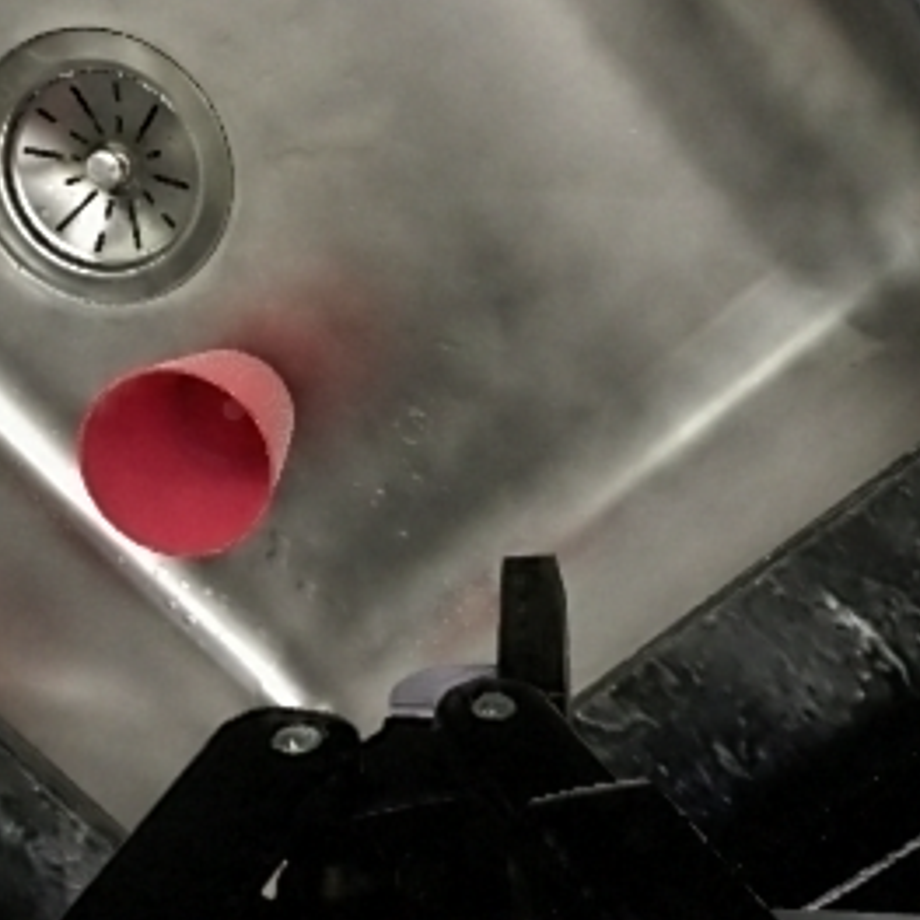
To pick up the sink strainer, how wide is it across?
8.1 centimeters

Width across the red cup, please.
8.1 centimeters

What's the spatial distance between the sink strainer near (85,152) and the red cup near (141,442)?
13.4 centimeters

